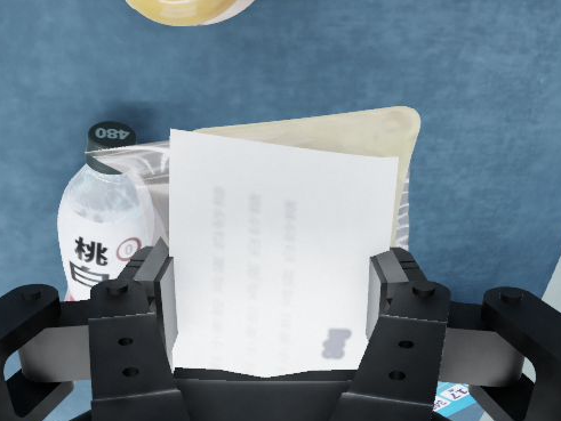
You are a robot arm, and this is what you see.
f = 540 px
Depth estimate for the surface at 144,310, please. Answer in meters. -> 0.104
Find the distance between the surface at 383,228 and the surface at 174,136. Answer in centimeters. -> 5.7
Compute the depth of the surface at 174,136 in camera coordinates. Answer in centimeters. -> 12.7
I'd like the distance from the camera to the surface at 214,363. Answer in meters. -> 0.141
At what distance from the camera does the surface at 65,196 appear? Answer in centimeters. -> 31.6
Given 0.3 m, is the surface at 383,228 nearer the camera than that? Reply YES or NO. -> YES.
